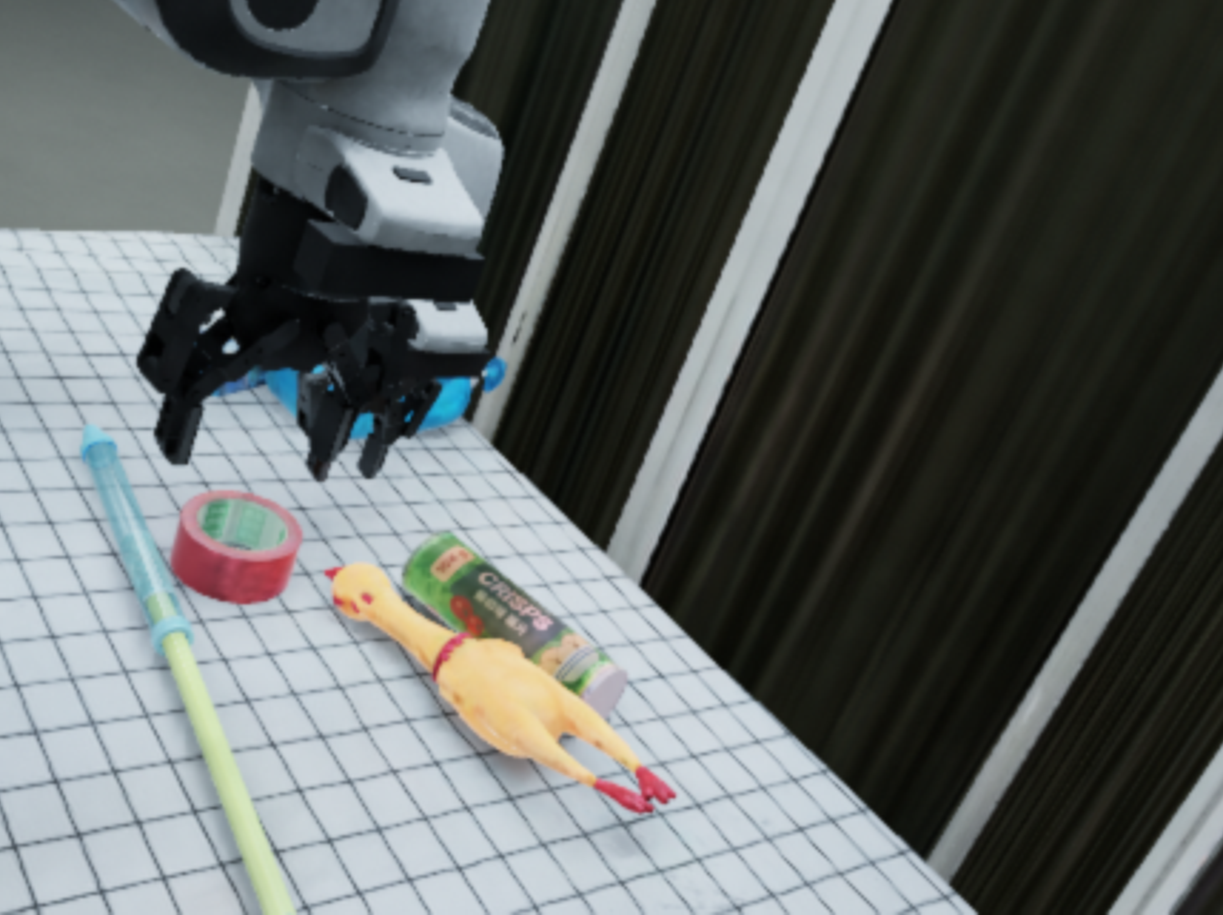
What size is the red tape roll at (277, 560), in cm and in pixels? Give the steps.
Real size: about 9.8 cm
Edge pixels: (176, 530), (294, 564)
Size in pixels = sqrt((294 - 176)^2 + (564 - 530)^2) = 123 px
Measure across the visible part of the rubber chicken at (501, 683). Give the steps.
Real size: about 6.8 cm
Edge pixels: (467, 725), (524, 656)
Size in pixels = sqrt((524 - 467)^2 + (725 - 656)^2) = 89 px
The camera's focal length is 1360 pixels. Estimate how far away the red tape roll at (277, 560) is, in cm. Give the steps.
Distance = focal length * real size / size in pixels = 1360 * 9.8 / 123 = 108.4 cm
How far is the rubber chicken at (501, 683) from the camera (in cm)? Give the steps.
Distance = focal length * real size / size in pixels = 1360 * 6.8 / 89 = 103.9 cm
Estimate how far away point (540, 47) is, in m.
1.865
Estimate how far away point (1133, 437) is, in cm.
146.7
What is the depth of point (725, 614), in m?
1.612
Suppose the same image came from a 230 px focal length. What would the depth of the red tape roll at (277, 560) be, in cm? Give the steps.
Distance = focal length * real size / size in pixels = 230 * 9.8 / 123 = 18.3 cm
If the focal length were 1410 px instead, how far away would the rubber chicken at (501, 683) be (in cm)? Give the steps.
Distance = focal length * real size / size in pixels = 1410 * 6.8 / 89 = 107.7 cm
